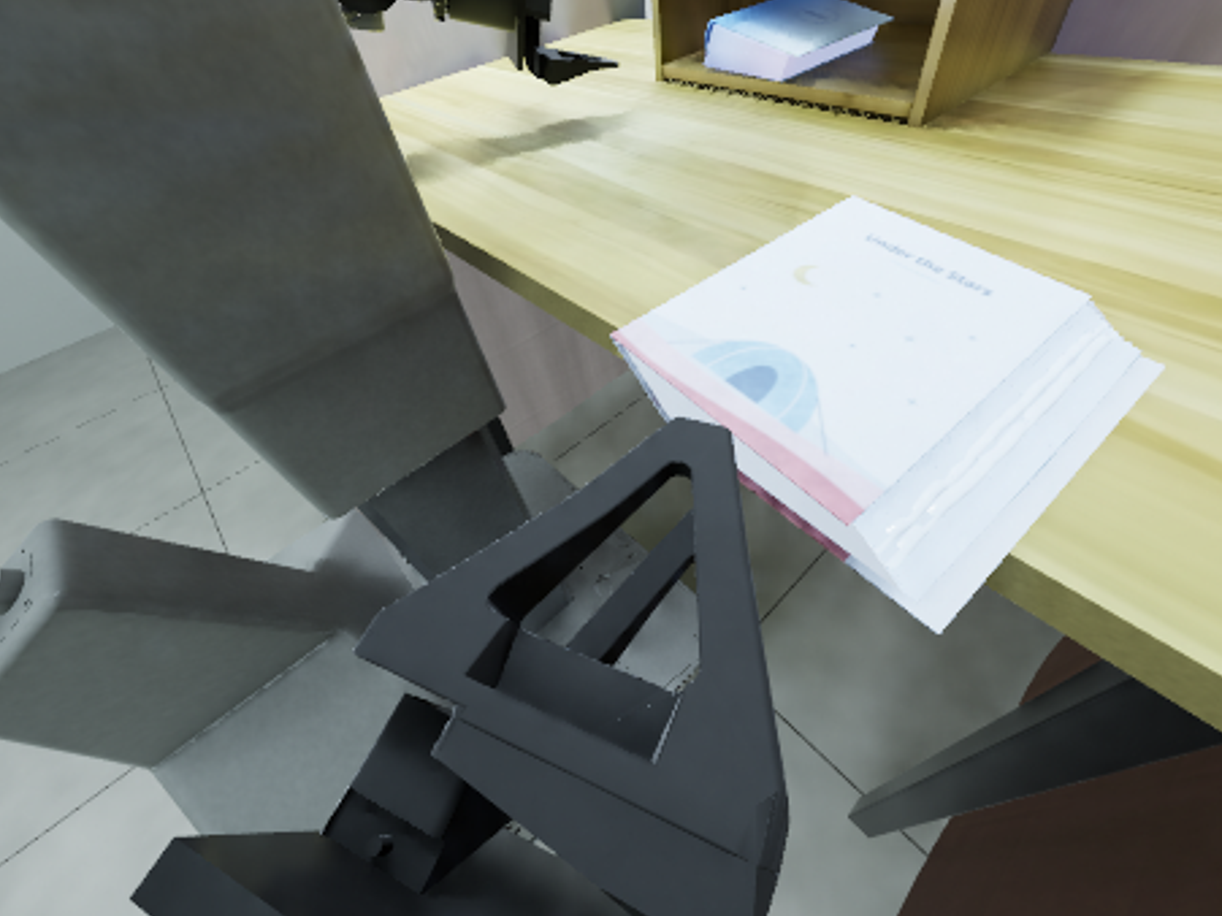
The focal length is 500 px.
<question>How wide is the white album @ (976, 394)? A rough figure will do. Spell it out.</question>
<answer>eighteen centimetres</answer>
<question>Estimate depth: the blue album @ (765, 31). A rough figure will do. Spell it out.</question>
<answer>fifty centimetres</answer>
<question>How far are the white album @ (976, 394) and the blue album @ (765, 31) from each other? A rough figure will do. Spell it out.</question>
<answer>fifty centimetres</answer>
